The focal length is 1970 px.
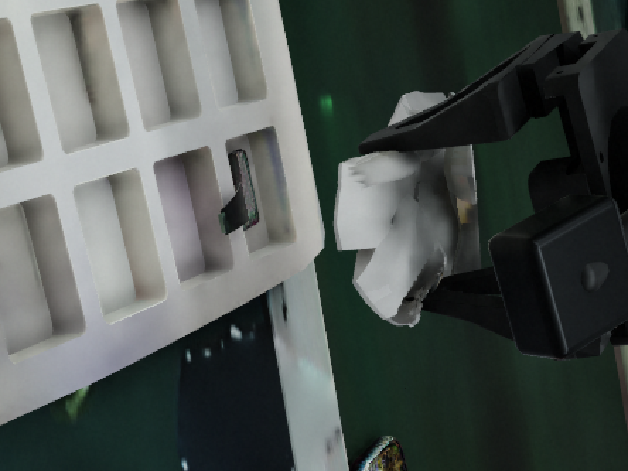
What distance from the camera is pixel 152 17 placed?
799 mm

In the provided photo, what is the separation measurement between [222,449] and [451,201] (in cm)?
14.4

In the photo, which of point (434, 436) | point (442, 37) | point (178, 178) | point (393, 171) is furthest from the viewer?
point (442, 37)

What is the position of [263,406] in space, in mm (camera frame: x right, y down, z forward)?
(-22, 74, 855)

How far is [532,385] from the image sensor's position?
1.14m

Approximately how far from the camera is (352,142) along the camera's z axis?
0.98m

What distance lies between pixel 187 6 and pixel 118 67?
0.213 ft

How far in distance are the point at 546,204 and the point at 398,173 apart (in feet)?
0.20

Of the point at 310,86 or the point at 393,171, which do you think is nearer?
the point at 393,171

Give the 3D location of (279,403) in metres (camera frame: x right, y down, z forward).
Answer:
(-0.015, 0.074, 0.867)

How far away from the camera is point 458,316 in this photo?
73.8cm

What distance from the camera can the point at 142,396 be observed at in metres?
0.77

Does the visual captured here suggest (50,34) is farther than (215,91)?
No

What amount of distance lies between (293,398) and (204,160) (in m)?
0.13

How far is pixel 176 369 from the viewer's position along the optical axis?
0.80 m

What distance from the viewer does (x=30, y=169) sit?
68.5 centimetres

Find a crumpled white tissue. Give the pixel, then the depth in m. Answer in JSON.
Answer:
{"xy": [427, 219], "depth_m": 0.755}

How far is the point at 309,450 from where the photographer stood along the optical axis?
883 mm
